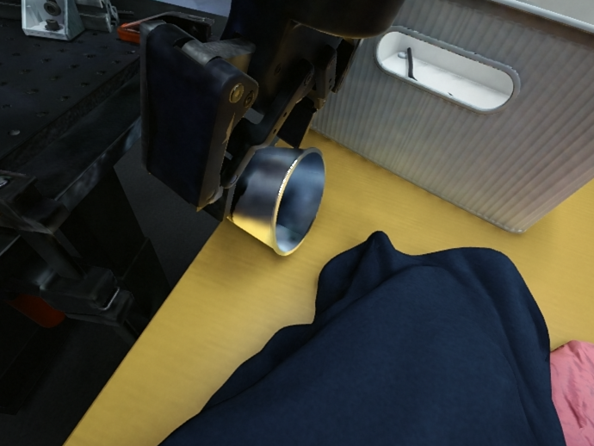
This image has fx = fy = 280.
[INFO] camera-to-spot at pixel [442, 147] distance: 25 cm
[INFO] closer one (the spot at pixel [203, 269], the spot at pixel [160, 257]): the spot at pixel [203, 269]
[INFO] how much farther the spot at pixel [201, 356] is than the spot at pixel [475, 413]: 8 cm
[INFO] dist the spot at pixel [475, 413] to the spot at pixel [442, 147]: 22 cm
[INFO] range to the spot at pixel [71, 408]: 73 cm
